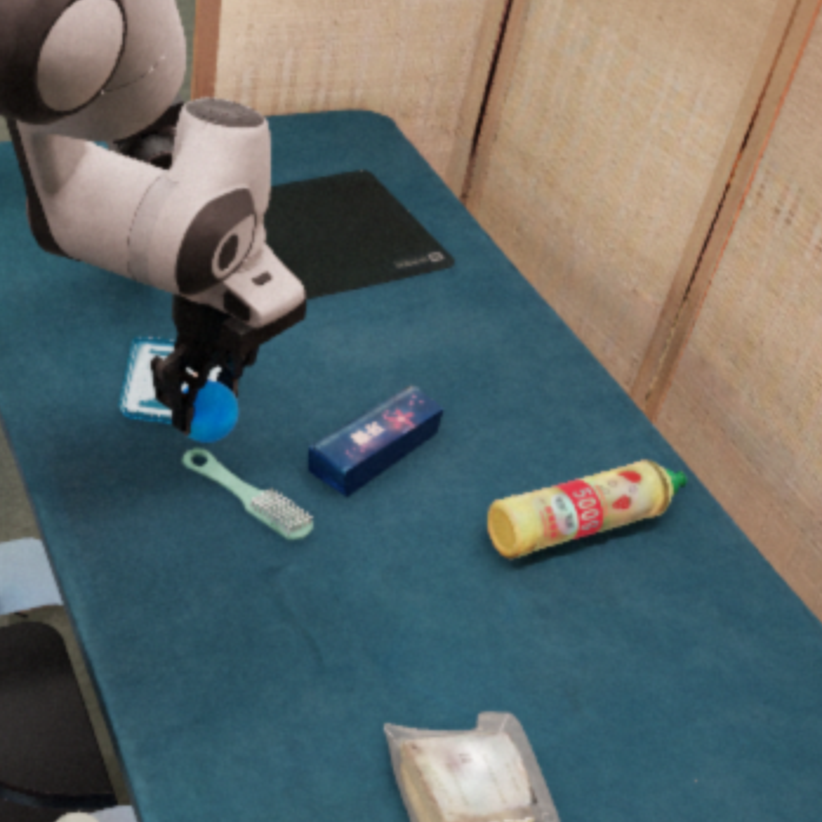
Operator: What's your best estimate of how long the yellow bottle at 509,516 is in centimeters? Write numbers in words.
Robot: twenty centimetres
Operator: Let me know whether the dark blue long box exceeds 7.9 centimetres in width.
Robot: no
Operator: The yellow bottle at 509,516 width in centimeters? Write numbers in words.
Robot: six centimetres
